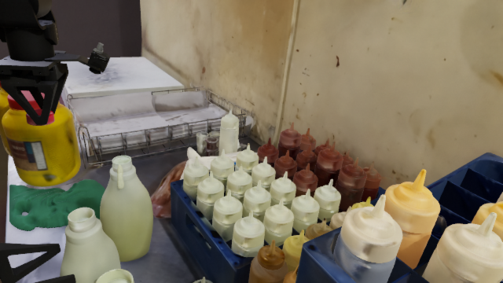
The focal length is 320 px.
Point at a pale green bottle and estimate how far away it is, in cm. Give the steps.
Pixel: (126, 221)
Opposite edges: (100, 208), (152, 208)
Size in the image = 152 - 100 = 52 px
Actual size ≈ 9.4 cm
Depth = focal length * actual size / size in the image = 320 * 9.4 / 52 = 57.8 cm
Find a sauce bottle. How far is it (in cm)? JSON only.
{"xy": [364, 258], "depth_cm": 30.2}
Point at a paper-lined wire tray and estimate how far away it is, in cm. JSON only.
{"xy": [108, 130], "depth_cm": 116.8}
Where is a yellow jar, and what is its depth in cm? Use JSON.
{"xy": [49, 163], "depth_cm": 80.8}
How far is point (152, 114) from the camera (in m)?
1.313
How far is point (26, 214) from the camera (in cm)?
75.5
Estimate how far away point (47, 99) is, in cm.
47.8
